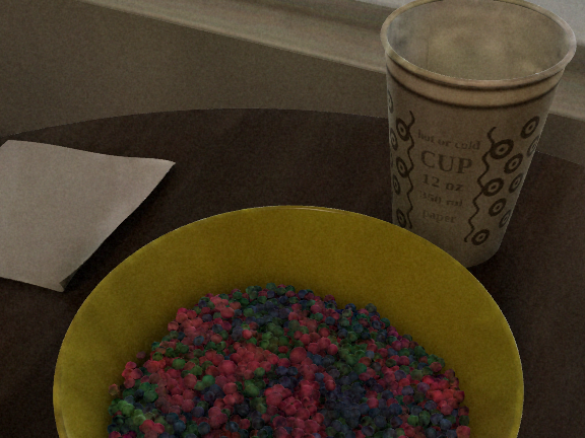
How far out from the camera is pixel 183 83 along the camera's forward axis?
1110 mm

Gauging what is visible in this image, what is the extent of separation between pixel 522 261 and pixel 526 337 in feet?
0.181

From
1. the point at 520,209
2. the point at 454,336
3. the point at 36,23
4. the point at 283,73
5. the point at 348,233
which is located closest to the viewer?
the point at 454,336

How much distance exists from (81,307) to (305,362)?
0.096m

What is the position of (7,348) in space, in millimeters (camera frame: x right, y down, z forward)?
(-140, 64, 396)

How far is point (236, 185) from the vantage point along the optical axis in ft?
1.618

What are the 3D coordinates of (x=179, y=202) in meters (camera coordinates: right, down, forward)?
(-0.068, -0.010, 0.481)

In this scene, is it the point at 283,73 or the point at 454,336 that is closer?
the point at 454,336

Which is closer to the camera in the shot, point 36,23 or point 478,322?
point 478,322

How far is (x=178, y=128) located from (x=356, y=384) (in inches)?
10.40

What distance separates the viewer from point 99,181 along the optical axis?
48.6 cm

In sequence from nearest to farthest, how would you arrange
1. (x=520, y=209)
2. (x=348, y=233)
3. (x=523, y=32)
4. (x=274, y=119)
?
(x=348, y=233) < (x=523, y=32) < (x=520, y=209) < (x=274, y=119)

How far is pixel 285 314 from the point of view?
14.33 inches

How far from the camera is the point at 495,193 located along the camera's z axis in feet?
1.298

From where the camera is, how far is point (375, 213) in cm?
47.1

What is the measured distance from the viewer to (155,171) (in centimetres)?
49.2

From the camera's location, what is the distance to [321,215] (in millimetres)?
371

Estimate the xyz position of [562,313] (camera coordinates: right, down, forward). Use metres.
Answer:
(0.136, 0.048, 0.409)

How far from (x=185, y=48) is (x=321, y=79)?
0.200 metres

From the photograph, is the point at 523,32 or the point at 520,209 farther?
the point at 520,209

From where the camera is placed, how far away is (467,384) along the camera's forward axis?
0.327 meters

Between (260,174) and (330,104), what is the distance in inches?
20.83
